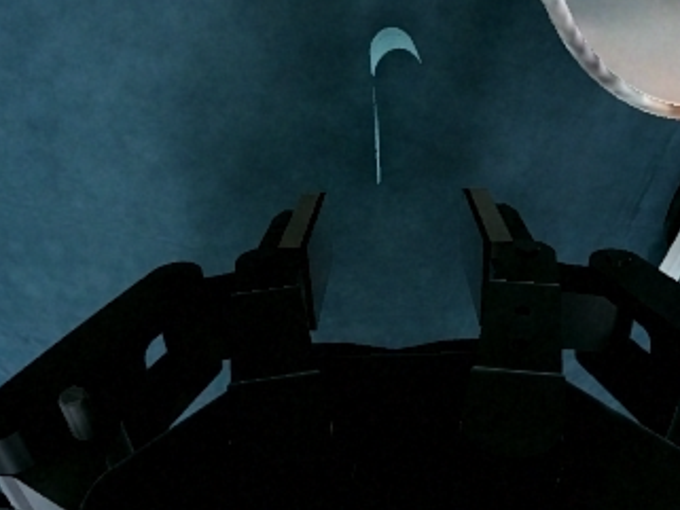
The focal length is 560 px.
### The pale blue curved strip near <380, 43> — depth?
I'd estimate 5.9 in.

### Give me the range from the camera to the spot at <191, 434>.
2.9 in.

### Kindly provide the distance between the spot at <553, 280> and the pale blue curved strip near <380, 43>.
Close to 3.4 in.

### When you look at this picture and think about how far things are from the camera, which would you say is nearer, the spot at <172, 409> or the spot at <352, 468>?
I'd say the spot at <352, 468>.

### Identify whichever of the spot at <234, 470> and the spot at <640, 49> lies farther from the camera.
The spot at <640, 49>, I'd say.

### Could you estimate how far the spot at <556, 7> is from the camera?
I'd estimate 2.9 in.

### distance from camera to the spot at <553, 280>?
About 3.9 in from the camera.

